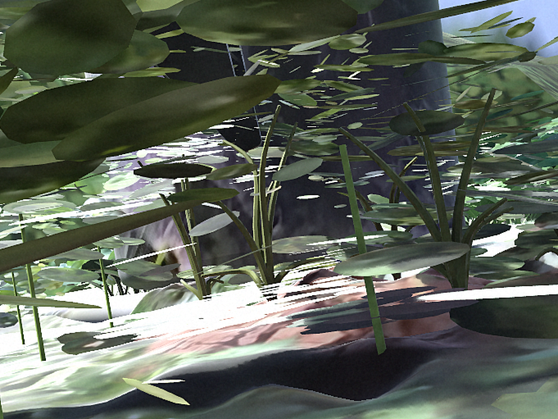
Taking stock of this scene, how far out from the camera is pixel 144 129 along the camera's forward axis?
77 mm

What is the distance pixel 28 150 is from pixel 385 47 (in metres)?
0.374

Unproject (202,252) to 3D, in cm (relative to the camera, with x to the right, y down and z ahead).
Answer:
(-4.9, 2.8, 41.3)

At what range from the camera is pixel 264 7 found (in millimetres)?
91

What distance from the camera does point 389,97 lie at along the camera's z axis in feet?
1.411

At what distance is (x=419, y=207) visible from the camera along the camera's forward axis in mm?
178

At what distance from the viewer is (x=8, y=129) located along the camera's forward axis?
0.093m

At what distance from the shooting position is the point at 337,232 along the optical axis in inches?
15.95

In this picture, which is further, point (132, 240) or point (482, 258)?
point (132, 240)

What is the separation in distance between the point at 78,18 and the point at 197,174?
0.157ft

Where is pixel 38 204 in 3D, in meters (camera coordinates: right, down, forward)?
(-0.102, -0.002, 0.276)

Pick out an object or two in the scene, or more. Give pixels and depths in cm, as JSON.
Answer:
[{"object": "small leafy weed", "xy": [269, 282], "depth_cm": 23.1}, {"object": "leafy plant", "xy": [353, 266], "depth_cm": 10.6}]

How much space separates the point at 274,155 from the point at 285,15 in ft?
0.502

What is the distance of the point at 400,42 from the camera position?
1.453 feet

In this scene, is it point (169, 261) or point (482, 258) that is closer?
point (482, 258)

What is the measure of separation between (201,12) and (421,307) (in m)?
0.080

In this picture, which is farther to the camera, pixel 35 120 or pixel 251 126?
pixel 251 126

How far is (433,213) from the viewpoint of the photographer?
237mm
